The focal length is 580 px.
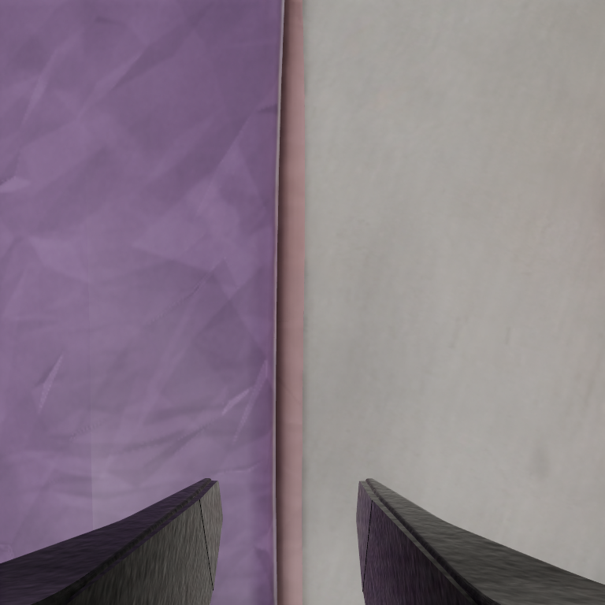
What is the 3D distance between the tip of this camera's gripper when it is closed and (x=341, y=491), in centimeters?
7.9

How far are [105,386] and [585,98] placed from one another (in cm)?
16.9

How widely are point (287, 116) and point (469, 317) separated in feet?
0.275

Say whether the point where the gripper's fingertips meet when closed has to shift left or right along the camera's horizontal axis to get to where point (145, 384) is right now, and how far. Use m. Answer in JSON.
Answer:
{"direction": "left", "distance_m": 0.043}

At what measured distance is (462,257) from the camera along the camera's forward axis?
180 mm

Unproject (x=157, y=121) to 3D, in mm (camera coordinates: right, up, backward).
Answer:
(-43, 53, -173)

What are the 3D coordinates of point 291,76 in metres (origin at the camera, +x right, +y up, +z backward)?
(-0.003, 0.070, -0.181)

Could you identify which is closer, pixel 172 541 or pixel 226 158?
pixel 172 541

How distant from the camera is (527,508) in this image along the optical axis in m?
0.176

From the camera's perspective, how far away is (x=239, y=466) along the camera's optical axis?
0.170 metres

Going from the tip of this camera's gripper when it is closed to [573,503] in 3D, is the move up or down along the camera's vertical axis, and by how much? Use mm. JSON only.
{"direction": "down", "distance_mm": 31}

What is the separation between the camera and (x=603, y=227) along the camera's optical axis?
0.587 feet

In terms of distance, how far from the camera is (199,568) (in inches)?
3.59

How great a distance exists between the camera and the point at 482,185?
0.591 ft

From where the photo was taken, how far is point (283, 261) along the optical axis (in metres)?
0.180

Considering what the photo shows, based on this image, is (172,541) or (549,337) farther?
(549,337)

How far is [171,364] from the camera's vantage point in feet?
0.560

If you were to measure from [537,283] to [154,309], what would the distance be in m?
0.116

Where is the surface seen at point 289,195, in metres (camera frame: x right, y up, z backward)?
(-0.004, 0.033, -0.180)

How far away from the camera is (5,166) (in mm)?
175

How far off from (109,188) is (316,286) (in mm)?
68

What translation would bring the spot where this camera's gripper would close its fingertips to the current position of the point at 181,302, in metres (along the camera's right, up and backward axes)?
(-0.032, 0.030, -0.065)

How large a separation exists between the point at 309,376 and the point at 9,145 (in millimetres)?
113

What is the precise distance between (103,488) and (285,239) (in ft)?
0.296

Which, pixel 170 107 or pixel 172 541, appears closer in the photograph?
pixel 172 541
